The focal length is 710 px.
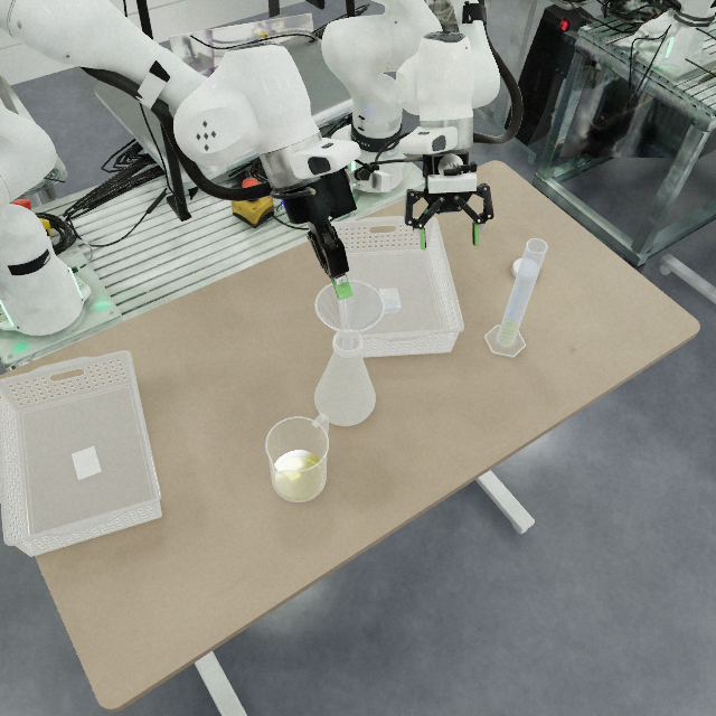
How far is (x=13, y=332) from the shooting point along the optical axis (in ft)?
4.66

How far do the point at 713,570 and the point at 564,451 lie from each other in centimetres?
51.6

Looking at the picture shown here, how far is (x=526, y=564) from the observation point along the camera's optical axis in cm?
198.1

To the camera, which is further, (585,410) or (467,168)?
(585,410)

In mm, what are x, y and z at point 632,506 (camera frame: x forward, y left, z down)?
(2105, -815, 440)

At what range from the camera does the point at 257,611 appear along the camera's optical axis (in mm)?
993

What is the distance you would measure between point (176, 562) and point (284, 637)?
91.0cm

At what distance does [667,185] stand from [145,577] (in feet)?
6.60

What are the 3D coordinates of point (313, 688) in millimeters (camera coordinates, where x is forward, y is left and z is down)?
(1760, 110, 821)

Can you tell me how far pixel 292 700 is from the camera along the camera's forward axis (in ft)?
5.71

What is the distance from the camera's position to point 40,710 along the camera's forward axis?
1.70m

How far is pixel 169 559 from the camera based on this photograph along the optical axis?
1032 mm

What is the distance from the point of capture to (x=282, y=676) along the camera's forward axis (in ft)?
5.82

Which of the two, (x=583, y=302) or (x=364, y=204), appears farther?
(x=364, y=204)

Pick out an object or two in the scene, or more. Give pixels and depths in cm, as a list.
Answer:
- clear plastic funnel (365, 307): 104.3 cm
- white plastic basket (94, 437): 114.4 cm
- graduated measuring cylinder (528, 271): 113.4 cm
- clear beaker (301, 440): 110.3 cm
- translucent white conical flask (338, 401): 113.6 cm

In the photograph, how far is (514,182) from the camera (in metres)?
1.58

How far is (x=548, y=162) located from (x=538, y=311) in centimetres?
151.0

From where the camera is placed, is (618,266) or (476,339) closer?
(476,339)
